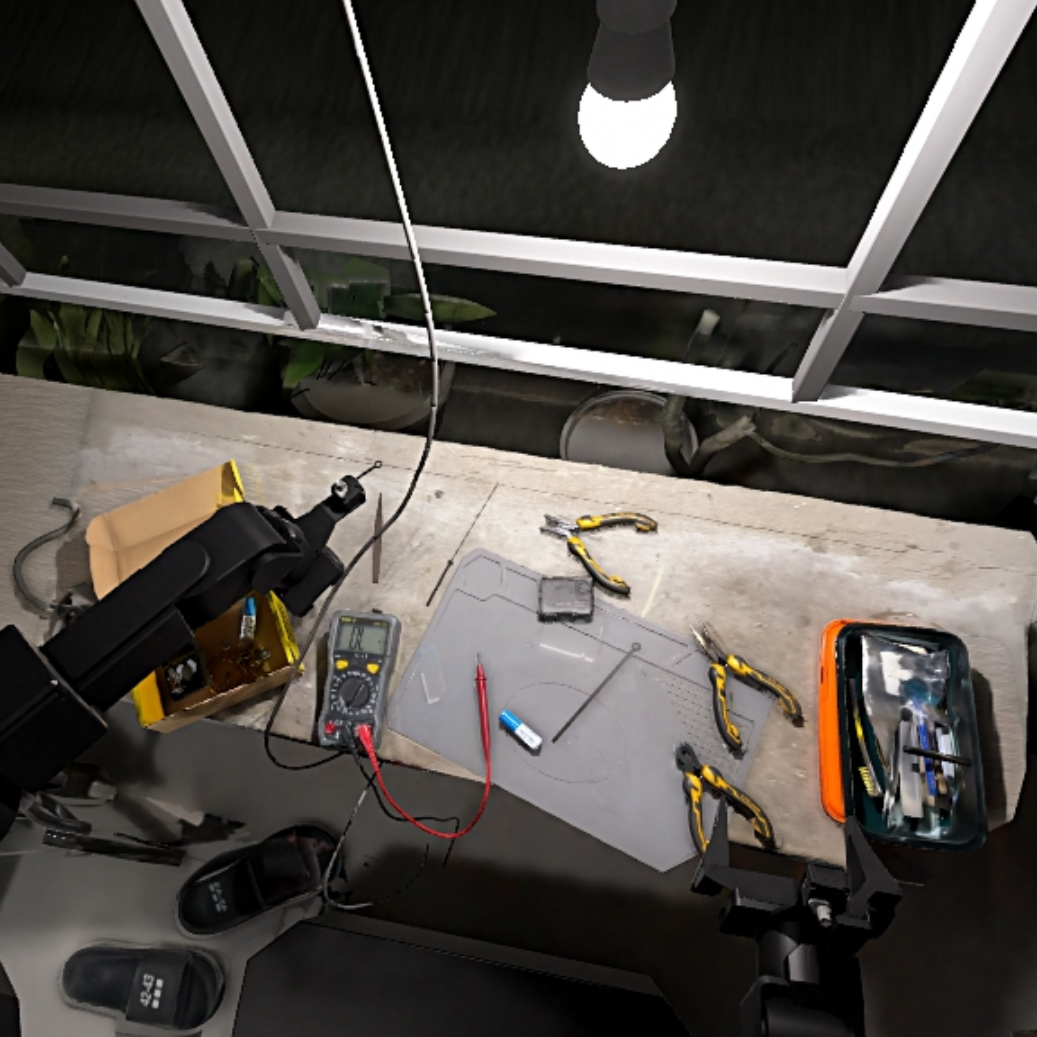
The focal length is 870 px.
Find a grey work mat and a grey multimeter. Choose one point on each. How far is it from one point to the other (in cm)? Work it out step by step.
Grey work mat: at (609, 769), depth ≈ 89.9 cm
Grey multimeter: at (366, 636), depth ≈ 94.9 cm
Offset across the image ≈ 28.6 cm
Depth offset = 94.9 - 89.9 = 5.0 cm
Straight-line distance = √(offset across the image² + depth offset²) = √(28.6² + 5.0²) = 29.0 cm
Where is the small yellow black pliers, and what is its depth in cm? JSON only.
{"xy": [600, 521], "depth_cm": 97.9}
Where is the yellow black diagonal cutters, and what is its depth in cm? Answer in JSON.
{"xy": [722, 787], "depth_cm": 85.8}
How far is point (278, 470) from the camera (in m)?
1.092
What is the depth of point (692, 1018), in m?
1.275
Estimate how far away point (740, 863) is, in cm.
133.7
